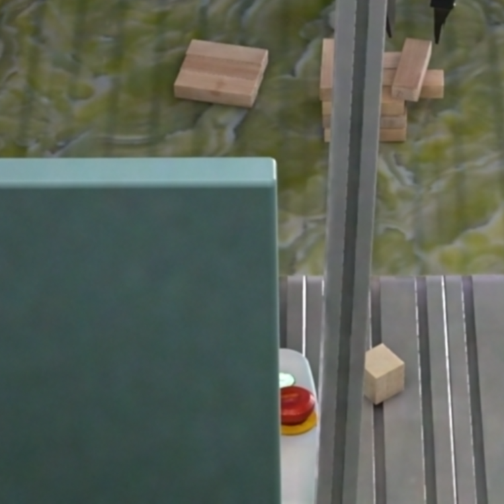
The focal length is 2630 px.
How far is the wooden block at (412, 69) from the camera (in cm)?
235.8
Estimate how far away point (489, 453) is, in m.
2.116
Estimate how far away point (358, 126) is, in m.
1.700
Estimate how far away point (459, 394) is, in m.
2.168
